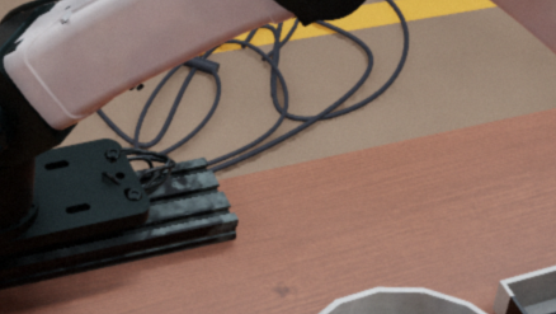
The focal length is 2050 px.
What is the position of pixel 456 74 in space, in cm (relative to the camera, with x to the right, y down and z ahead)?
(23.1, -10.7, 266.0)

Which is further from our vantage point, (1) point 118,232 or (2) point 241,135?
(2) point 241,135

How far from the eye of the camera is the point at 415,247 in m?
1.33

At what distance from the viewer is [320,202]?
4.431 feet

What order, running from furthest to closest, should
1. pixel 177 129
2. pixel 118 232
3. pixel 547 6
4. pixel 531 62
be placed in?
pixel 531 62 → pixel 177 129 → pixel 118 232 → pixel 547 6

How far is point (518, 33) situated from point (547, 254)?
1.42 m

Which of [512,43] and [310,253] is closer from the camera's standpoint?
[310,253]

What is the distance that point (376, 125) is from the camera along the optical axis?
2.57 metres

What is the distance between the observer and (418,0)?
9.064 feet

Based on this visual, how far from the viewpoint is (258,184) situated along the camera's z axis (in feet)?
4.45

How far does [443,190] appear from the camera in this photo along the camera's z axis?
137.3cm

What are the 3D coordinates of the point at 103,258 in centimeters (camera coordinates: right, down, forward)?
(-10.9, 6.4, 128.2)

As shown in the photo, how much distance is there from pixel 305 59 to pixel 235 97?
0.12 metres

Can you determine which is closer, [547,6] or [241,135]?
[547,6]

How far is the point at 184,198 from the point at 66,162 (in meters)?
0.08

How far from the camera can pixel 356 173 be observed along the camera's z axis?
1375mm

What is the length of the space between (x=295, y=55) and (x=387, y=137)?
0.18 metres

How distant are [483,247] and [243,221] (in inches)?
6.19

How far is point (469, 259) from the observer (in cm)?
132.8

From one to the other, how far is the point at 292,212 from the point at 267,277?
6.2cm

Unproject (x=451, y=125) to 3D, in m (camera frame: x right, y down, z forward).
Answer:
(0.218, -0.040, 2.586)

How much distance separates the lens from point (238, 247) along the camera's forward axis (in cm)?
131.2

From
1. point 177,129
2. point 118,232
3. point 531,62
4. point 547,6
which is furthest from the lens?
point 531,62
